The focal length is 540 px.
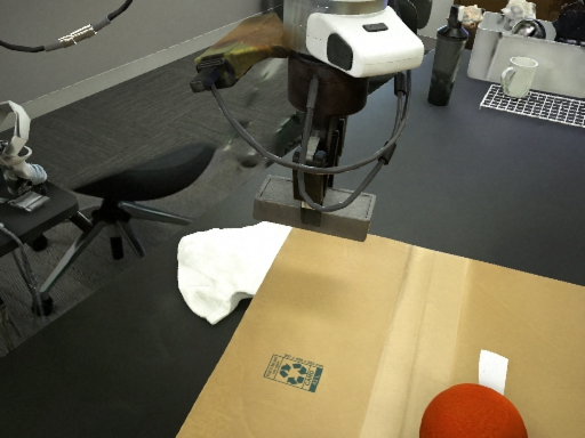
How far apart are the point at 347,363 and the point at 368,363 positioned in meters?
0.020

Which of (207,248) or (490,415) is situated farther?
(207,248)

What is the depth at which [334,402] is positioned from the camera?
490 millimetres

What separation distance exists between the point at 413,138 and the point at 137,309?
0.872m

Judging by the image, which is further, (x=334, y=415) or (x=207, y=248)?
(x=207, y=248)

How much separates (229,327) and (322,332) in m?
0.372

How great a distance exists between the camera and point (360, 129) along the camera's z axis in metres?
1.479

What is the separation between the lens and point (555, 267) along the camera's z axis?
1.057 meters

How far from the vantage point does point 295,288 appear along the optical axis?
1.982 feet

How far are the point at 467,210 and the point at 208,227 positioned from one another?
1.856 feet

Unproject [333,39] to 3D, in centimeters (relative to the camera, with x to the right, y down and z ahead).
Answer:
(3.2, -14.0, 42.3)

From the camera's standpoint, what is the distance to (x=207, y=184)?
2.529m

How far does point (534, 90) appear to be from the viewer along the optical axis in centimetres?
174.9

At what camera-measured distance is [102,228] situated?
7.341 feet

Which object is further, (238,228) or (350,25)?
(238,228)

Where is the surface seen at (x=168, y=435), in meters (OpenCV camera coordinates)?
(-0.169, 0.295, 0.739)

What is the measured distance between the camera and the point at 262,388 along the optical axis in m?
0.499
